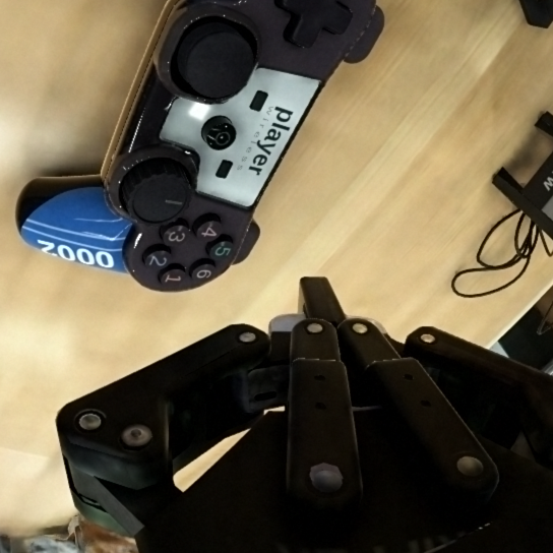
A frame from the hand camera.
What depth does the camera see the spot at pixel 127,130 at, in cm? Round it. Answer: 12 centimetres
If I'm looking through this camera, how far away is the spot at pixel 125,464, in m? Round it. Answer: 0.07 metres
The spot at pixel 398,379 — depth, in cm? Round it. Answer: 9 centimetres
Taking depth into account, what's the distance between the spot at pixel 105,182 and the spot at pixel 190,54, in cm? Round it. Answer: 5 centimetres
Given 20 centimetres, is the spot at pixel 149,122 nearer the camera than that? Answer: Yes
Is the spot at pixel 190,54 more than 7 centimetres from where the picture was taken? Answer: Yes
